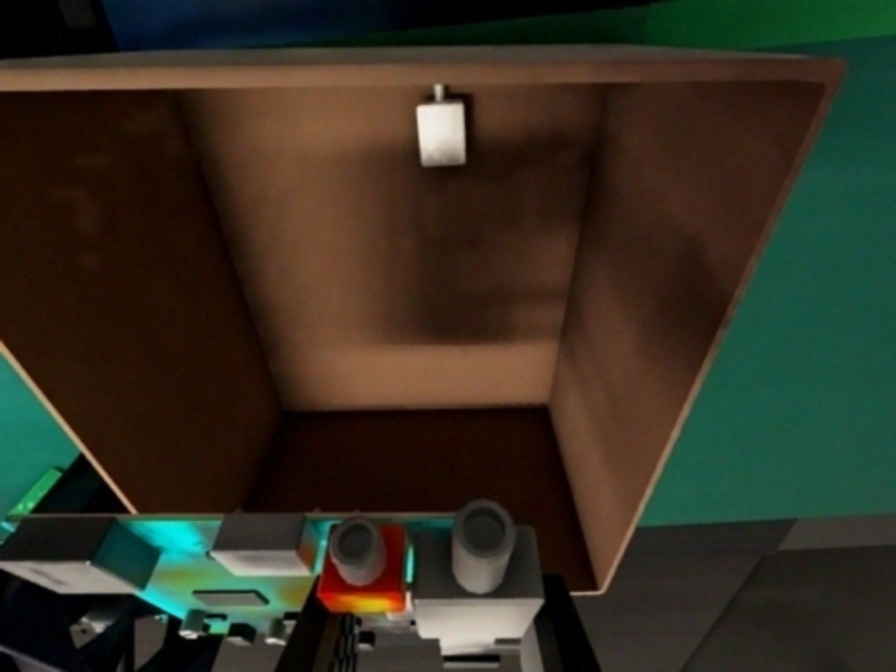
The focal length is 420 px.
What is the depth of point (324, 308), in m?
0.228
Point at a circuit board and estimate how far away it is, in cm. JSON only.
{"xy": [480, 573], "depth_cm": 5.9}
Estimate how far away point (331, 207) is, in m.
0.196
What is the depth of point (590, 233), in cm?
18.9
